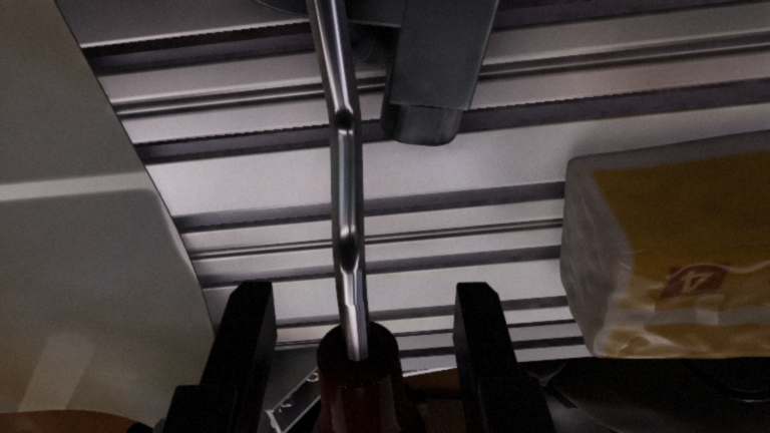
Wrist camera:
(1) What is the current distance between the fingertips and the grey mechanism at (438,71)?
A. 16 centimeters
B. 33 centimeters
C. 3 centimeters
D. 7 centimeters
Solution: D
(2) Does the TCP fall short of pixel (367,157) after 5 centimeters along its heading?
A. Yes
B. No
Solution: A
(3) Looking down the gripper's axis, how far ahead of the tips is pixel (603,286)?
A. 9 centimeters
B. 6 centimeters
C. 16 centimeters
D. 27 centimeters
Solution: B
(4) gripper axis vs pixel (603,286): inside 3.9 centimeters?
A. Yes
B. No
Solution: B
(5) Please estimate the fingertips' distance from pixel (10,371).
A. 29 centimeters
B. 62 centimeters
Solution: A
